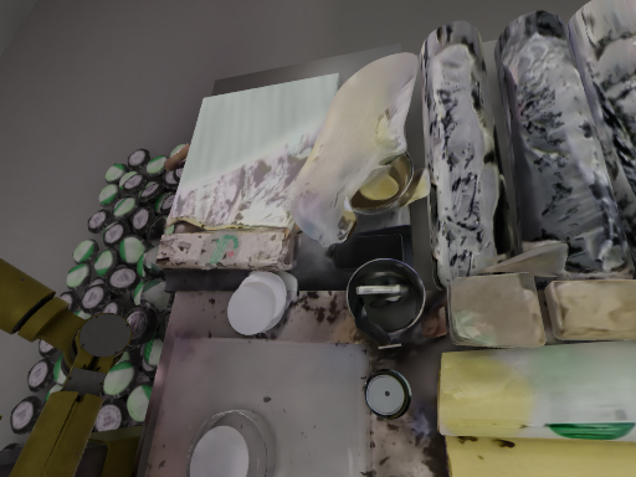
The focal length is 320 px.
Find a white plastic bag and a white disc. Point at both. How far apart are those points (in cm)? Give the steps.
White plastic bag: pixel (375, 92), depth ≈ 92.7 cm
White disc: pixel (255, 299), depth ≈ 82.9 cm
Difference in the image plane ≈ 66.0 cm
Depth difference = 92.7 - 82.9 = 9.8 cm
Distance = √(difference in the image plane² + depth difference²) = √(66.0² + 9.8²) = 66.7 cm
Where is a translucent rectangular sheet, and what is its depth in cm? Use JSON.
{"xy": [286, 384], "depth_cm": 73.8}
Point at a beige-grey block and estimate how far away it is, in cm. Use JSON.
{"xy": [516, 307], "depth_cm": 62.7}
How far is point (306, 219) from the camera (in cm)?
83.9
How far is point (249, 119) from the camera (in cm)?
110.7
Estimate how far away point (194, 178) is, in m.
1.063
